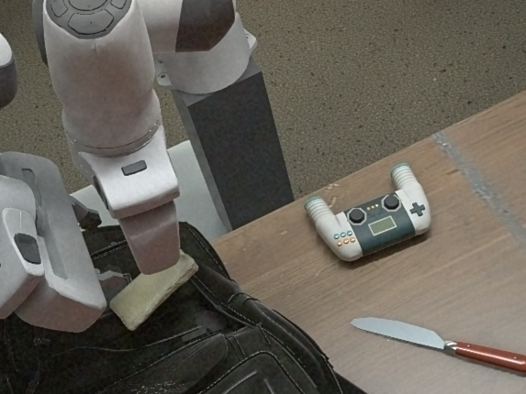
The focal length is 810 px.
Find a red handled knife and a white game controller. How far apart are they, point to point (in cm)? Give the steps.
Red handled knife: pixel (395, 327), depth ~ 100.0 cm
White game controller: pixel (380, 215), depth ~ 107.0 cm
Gap across the image ~ 12.9 cm
Depth gap = 107.0 - 100.0 = 7.0 cm
Total distance = sqrt(gap across the image**2 + depth gap**2) = sqrt(12.9**2 + 7.0**2) = 14.7 cm
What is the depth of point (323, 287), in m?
1.061
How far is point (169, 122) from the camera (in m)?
2.510
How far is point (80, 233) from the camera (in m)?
0.795
